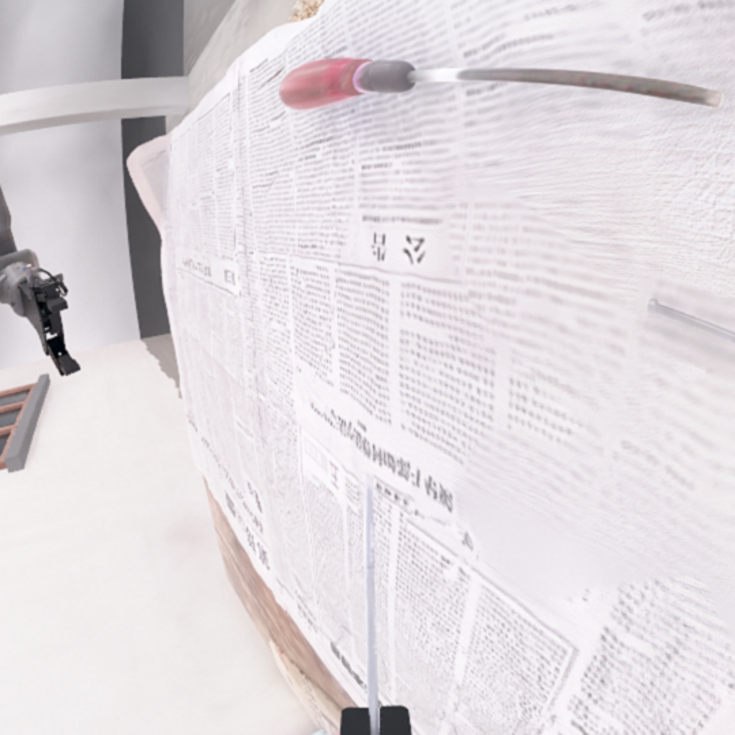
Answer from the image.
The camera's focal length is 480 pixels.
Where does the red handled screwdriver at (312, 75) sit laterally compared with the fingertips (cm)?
Left: 2.4 centimetres.
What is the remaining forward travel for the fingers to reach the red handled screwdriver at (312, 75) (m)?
About 0.063 metres.
